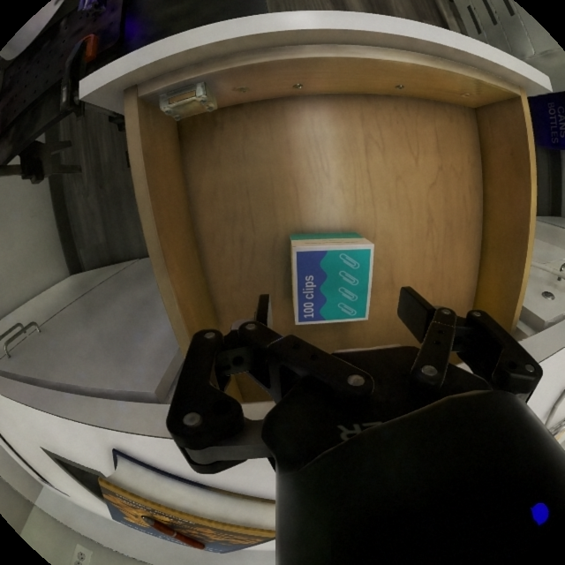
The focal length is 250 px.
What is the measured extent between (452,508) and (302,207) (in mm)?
253

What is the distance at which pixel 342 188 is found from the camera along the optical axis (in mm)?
240

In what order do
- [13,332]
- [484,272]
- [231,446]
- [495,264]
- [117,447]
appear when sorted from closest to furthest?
[231,446] < [117,447] < [495,264] < [484,272] < [13,332]

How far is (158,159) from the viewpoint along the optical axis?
176 mm

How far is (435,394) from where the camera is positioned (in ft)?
0.21

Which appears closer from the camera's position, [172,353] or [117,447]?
[117,447]

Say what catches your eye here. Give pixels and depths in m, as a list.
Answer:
- red pen (184, 539): 0.168 m

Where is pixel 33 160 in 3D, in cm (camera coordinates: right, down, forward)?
(-40.4, -19.8, 22.7)

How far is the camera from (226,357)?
10.6cm

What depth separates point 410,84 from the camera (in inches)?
6.50

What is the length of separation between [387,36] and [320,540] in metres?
0.24

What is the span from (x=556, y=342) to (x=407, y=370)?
0.26 meters

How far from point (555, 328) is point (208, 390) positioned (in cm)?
35.8

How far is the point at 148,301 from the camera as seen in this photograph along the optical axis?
17.07 inches

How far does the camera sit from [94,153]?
80.8cm

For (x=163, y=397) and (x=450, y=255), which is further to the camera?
(x=450, y=255)

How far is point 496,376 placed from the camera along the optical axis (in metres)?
0.07

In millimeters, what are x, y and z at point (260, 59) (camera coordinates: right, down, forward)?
(-15, -156, 127)
